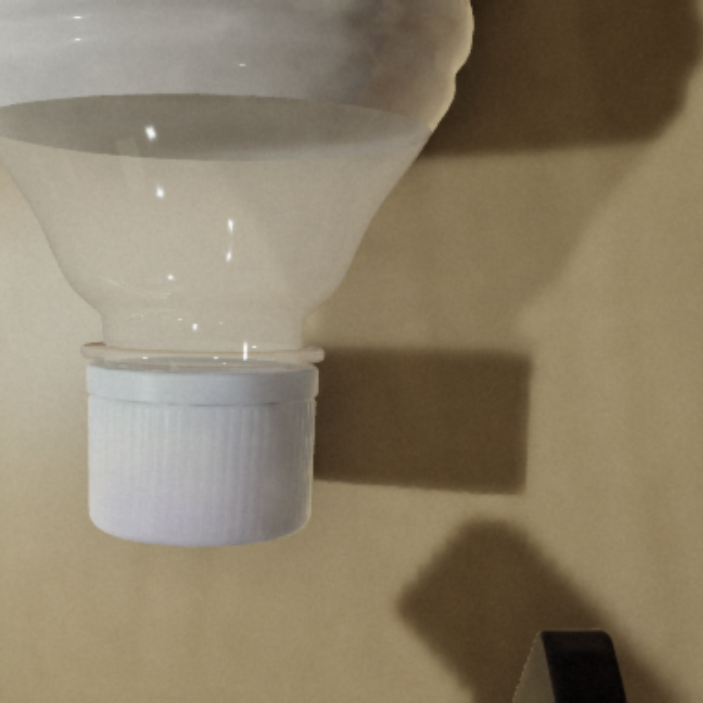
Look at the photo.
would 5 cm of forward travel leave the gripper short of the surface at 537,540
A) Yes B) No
B
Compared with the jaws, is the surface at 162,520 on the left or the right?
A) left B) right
A
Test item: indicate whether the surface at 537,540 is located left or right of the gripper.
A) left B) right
B
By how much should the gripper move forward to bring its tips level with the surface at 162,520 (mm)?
14 mm
